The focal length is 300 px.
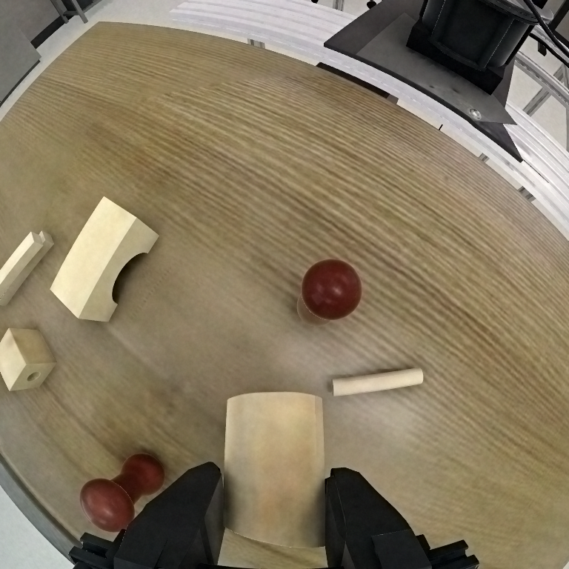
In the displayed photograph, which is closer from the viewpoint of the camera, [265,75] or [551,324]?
[551,324]

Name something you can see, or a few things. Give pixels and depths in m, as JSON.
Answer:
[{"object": "thin wooden strip", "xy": [3, 302], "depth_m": 0.151}, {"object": "red wooden peg", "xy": [98, 503], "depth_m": 0.082}, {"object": "grooved wooden block", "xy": [290, 428], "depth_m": 0.083}, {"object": "thin wooden stick", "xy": [394, 380], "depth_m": 0.134}]

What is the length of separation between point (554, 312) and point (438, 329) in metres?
0.104

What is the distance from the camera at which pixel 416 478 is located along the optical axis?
0.434ft

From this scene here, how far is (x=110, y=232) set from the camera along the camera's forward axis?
0.429ft

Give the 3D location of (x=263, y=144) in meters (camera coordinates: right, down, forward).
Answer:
(-0.013, -0.087, 0.169)

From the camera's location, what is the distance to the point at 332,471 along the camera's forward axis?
0.081 metres

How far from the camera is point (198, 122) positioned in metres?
0.174

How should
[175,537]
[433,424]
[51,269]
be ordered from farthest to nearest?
1. [51,269]
2. [433,424]
3. [175,537]

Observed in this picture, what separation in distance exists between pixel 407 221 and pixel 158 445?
192mm

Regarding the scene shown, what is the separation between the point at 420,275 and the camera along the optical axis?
152 mm

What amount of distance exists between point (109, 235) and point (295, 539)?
151 mm

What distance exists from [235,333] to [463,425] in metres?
0.142

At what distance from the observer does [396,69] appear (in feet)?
0.596

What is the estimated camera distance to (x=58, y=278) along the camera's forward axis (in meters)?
0.128

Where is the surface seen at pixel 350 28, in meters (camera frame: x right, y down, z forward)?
(0.060, -0.233, 0.194)

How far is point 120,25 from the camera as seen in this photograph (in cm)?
21.0
